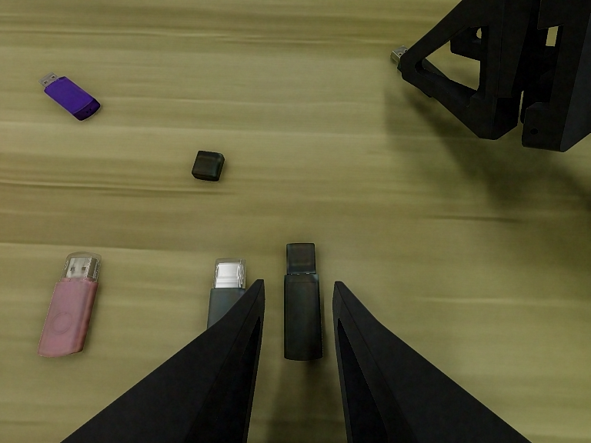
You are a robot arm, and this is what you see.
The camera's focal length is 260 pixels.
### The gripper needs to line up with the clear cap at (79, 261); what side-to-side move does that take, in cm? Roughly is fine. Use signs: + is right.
-12

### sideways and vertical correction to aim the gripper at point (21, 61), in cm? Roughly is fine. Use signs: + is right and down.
-22, -9

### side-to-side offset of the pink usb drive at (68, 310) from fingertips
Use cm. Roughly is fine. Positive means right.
-12

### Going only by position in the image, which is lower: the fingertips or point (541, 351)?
Point (541, 351)

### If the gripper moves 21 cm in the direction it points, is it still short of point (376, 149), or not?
No

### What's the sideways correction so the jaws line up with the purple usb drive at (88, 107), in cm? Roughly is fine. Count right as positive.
-15

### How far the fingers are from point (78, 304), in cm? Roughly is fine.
12

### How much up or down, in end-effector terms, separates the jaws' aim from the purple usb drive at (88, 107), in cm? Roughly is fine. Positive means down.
-6

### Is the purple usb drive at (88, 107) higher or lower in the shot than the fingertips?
Higher

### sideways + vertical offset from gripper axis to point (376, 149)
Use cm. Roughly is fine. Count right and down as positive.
+5, -4

